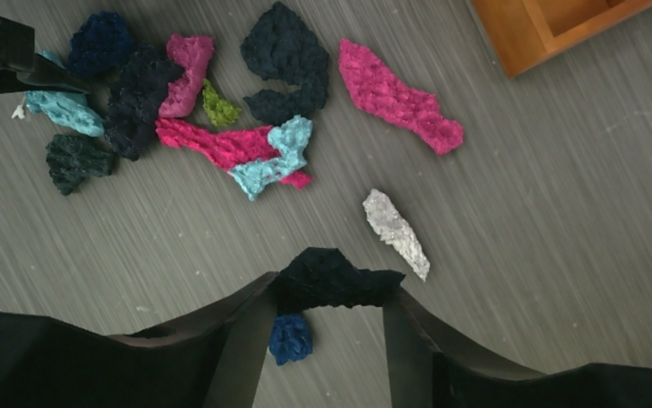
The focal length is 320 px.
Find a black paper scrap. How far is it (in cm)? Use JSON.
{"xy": [318, 266], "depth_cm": 11.9}
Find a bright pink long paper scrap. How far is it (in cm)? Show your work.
Pixel: (362, 84)
Edges: (338, 61), (460, 144)
Size in the image = √((460 - 338)² + (144 - 61)²) = 148 px
Actual size ≈ 11.5 cm
Distance from the camera = focal length × actual size / size in the image = 320 × 11.5 / 148 = 24.9 cm
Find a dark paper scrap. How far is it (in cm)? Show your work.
Pixel: (277, 47)
Edges: (246, 66), (328, 61)
Size in the image = √((328 - 246)² + (66 - 61)²) = 82 px
Actual size ≈ 6.3 cm
Distance from the camera = focal length × actual size / size in the image = 320 × 6.3 / 82 = 24.6 cm
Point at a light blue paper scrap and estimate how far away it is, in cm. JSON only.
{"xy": [61, 108], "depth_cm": 24.3}
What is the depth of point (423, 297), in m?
0.263
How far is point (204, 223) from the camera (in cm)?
26.5
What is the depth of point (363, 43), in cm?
25.5
